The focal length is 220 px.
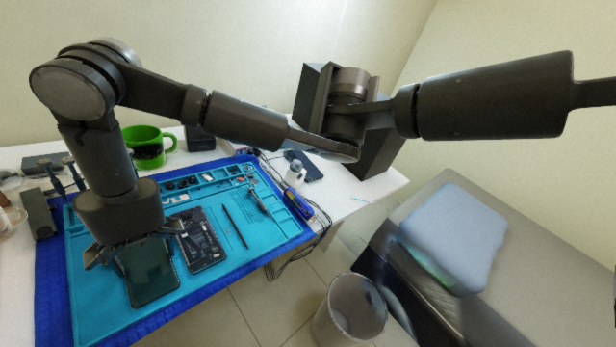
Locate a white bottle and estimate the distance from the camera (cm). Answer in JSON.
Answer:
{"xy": [290, 175], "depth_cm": 68.2}

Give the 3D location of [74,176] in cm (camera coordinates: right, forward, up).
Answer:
(-46.4, 44.5, -0.7)

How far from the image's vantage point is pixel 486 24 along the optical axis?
1289mm

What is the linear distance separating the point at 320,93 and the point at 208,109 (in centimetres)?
17.7

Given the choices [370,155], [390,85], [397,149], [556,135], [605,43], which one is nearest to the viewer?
[556,135]

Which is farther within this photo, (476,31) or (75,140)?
(476,31)

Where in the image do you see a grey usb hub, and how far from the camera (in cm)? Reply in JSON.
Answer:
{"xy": [40, 227], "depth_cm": 42.8}

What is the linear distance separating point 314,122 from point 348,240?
4.478ft

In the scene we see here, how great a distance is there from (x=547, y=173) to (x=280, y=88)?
1.573 meters

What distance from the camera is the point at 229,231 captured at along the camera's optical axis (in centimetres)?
52.6

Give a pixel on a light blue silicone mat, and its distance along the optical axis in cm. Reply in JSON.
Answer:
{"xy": [110, 299], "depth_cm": 38.3}

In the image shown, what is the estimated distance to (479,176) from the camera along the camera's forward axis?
5.025 feet

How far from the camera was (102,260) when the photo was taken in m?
0.344

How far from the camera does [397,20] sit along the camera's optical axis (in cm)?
127.7

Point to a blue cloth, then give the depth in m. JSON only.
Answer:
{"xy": [143, 330], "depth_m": 0.366}

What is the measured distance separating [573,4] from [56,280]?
206.0 centimetres

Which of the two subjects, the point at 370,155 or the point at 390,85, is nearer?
the point at 370,155

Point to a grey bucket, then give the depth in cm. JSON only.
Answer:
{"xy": [364, 315], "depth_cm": 105.1}

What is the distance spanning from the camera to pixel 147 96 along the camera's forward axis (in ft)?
0.858

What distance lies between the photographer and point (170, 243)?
418 millimetres

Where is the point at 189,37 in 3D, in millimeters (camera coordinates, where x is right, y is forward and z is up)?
(-358, 675, 410)

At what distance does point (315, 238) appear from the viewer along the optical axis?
1.488 m
